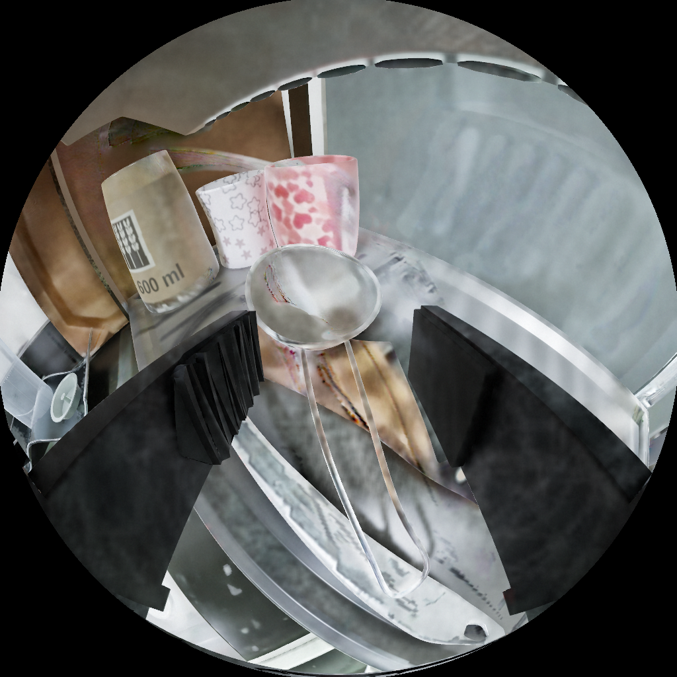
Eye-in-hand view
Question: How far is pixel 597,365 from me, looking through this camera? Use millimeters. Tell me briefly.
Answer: 108 mm, roughly.

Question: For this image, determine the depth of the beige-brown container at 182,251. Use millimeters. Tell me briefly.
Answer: Close to 153 mm.

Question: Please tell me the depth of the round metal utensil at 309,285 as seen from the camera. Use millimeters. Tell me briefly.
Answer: 156 mm from the camera.

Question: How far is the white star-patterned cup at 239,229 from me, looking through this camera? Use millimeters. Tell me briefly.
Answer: Estimated at 177 mm.

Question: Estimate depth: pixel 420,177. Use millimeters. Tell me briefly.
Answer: Roughly 223 mm from the viewpoint.

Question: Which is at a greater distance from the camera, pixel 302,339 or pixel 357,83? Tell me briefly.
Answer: Farther: pixel 357,83

